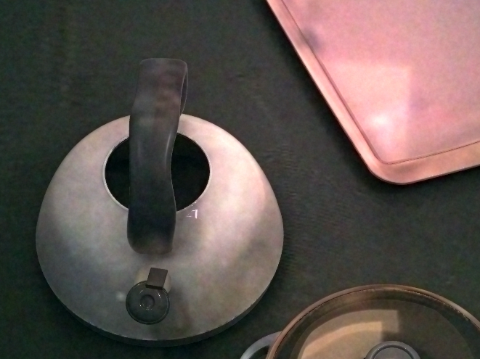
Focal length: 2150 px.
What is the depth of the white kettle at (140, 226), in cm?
107.9
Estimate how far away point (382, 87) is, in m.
1.182
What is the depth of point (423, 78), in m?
1.186
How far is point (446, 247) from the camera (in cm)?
112.5
